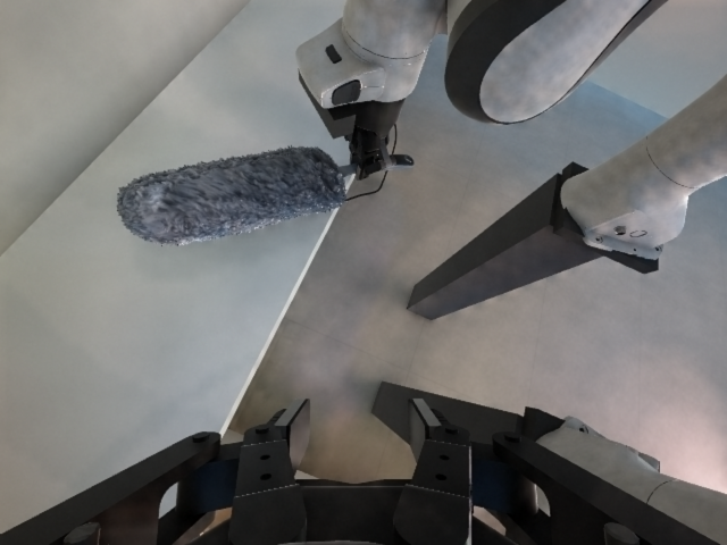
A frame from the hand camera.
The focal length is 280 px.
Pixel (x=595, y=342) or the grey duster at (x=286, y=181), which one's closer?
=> grey duster at (x=286, y=181)
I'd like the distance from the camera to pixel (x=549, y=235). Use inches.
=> 22.7
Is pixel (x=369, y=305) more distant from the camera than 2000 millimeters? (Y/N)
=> N
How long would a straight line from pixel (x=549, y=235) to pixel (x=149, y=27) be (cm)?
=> 82.2
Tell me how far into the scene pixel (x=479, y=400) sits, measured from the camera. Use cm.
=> 132.6
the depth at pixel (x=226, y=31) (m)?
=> 0.611
